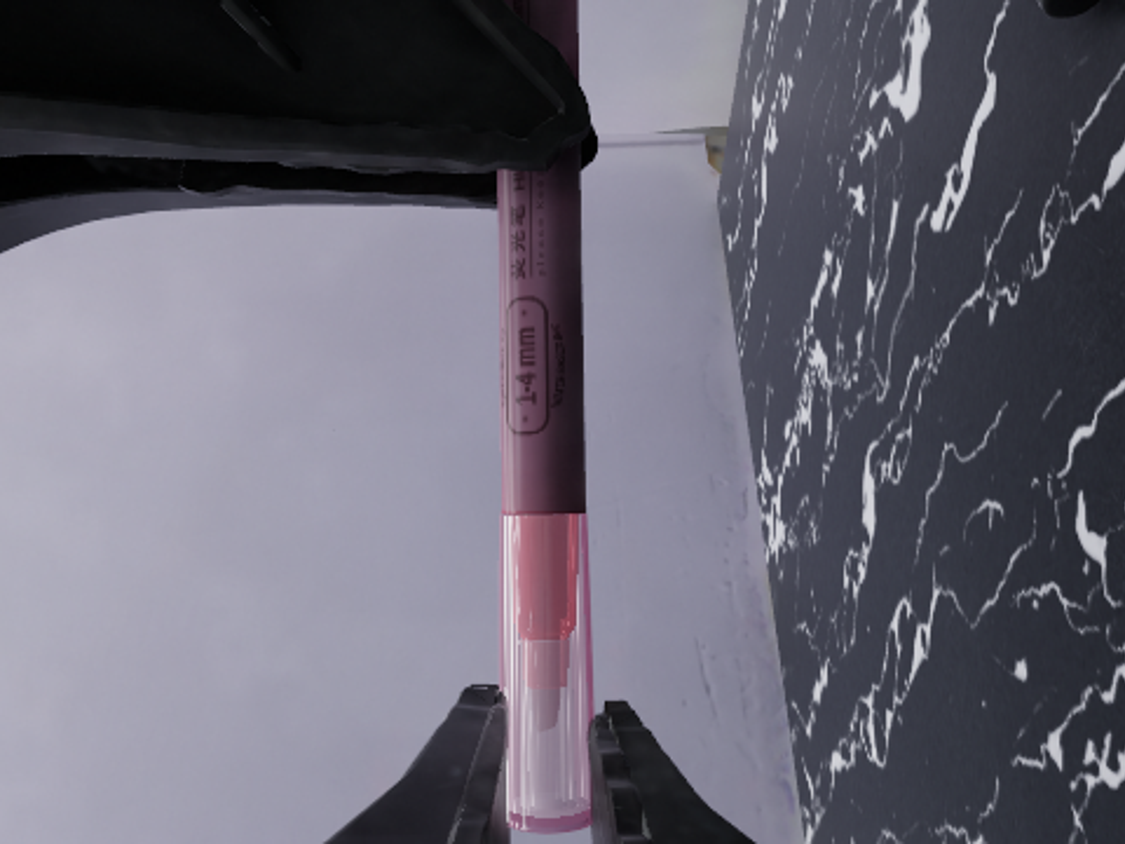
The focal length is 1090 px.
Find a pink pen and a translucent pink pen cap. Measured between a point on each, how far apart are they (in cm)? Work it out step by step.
Pink pen: at (528, 198), depth: about 13.9 cm
Translucent pink pen cap: at (542, 591), depth: about 13.6 cm
Offset in the image plane: about 5.0 cm
Depth offset = 13.9 - 13.6 = 0.3 cm
Distance = sqrt(offset in the image plane^2 + depth offset^2) = sqrt(5.0^2 + 0.3^2) = 5.0 cm
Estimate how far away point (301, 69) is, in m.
0.136
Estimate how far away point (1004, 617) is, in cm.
26.0
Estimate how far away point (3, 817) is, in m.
0.491
